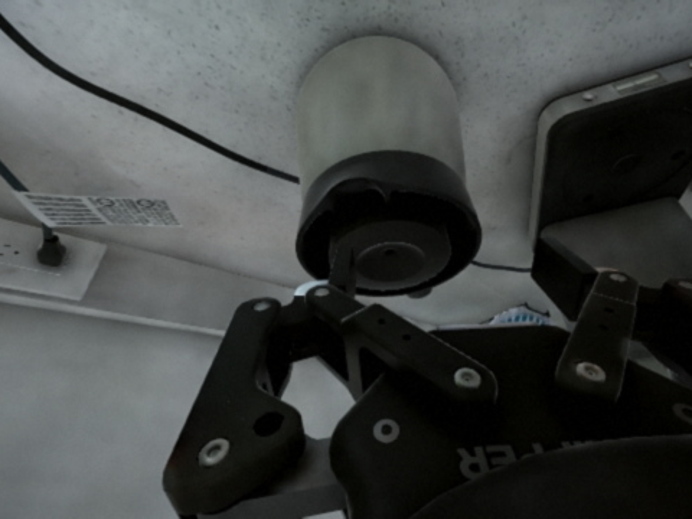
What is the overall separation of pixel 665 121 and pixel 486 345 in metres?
0.37

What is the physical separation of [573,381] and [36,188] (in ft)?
1.82

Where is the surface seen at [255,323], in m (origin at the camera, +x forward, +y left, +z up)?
(0.099, 0.025, -0.018)

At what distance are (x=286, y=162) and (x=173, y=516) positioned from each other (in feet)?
1.44

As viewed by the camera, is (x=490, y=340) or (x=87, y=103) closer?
(x=490, y=340)

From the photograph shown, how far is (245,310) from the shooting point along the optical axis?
10.5 cm

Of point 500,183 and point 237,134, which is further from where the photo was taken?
point 500,183

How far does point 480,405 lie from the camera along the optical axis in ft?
0.20

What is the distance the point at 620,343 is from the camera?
68mm

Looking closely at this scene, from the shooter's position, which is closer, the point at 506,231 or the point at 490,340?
the point at 490,340

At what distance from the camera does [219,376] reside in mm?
81

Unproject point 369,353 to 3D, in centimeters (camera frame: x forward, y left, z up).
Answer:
(9.3, -0.8, -2.7)

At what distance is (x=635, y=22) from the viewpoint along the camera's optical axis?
0.25 metres

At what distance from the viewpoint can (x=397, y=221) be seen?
0.20 meters

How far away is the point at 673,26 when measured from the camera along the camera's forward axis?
252 mm

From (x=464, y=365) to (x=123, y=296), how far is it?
52.8 cm

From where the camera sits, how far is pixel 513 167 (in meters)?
0.38

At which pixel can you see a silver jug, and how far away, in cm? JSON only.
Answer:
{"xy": [346, 121], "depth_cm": 22.5}
